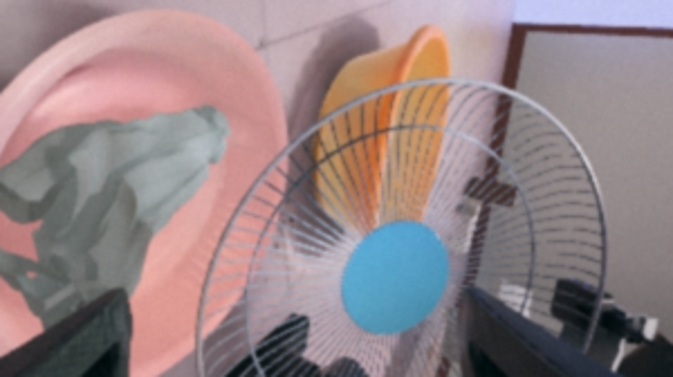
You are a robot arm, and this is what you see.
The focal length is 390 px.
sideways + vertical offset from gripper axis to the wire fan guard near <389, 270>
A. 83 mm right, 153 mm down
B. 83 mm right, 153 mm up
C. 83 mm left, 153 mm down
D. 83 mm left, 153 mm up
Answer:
A
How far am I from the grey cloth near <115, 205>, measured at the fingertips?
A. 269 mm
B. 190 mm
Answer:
B
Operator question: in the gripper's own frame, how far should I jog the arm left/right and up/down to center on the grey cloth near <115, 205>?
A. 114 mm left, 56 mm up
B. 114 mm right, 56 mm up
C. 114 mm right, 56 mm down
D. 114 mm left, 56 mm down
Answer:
D
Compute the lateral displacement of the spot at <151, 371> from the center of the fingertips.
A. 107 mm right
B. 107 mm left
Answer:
B
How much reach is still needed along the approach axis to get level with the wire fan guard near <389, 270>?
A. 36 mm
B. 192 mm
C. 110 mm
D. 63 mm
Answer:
B
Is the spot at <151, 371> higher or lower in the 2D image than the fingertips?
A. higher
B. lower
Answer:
B
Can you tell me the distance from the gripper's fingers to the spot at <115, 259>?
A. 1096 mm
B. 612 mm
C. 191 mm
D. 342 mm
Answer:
C
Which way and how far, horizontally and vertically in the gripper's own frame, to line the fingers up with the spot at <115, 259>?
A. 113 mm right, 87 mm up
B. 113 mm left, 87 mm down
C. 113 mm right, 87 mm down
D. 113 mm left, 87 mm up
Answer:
B
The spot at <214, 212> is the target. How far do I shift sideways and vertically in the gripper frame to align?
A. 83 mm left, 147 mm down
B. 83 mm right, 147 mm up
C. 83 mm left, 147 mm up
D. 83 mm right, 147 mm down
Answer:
A
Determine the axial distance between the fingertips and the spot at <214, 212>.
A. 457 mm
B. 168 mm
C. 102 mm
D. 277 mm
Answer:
D
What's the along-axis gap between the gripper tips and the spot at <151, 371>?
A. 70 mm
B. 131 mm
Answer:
B
